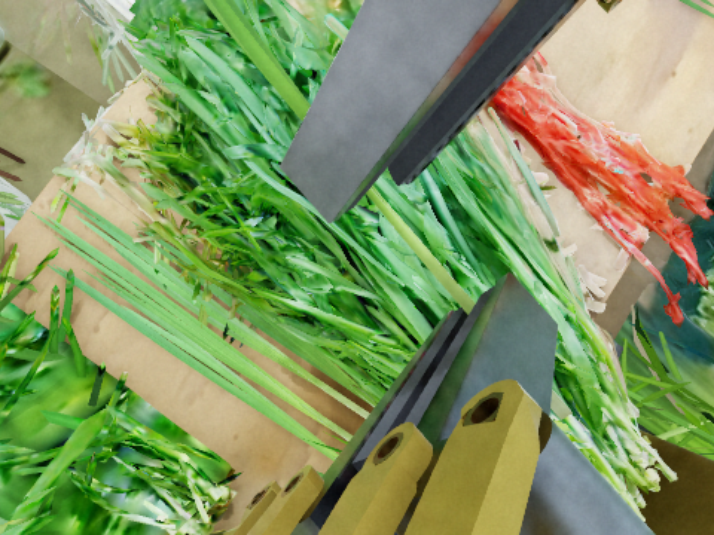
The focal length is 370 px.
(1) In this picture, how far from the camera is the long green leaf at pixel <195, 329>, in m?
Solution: ~0.303 m
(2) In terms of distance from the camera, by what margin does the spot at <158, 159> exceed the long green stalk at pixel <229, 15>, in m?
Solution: ~0.186 m
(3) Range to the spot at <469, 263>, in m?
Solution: ~0.217 m
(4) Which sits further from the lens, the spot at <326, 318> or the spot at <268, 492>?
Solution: the spot at <326, 318>
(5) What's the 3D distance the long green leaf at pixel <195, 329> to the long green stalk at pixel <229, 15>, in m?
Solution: ~0.239 m
